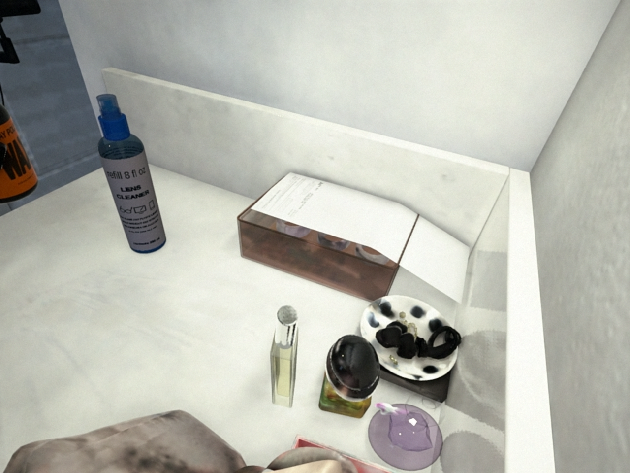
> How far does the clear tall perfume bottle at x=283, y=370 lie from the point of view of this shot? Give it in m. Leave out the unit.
0.288
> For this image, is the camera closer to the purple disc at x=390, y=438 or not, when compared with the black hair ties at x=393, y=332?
Yes
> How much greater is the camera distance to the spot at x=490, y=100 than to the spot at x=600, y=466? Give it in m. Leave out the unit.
0.245
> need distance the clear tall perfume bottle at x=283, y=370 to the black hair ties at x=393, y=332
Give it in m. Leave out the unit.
0.117
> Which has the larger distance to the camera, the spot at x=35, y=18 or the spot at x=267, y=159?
spot at x=35, y=18
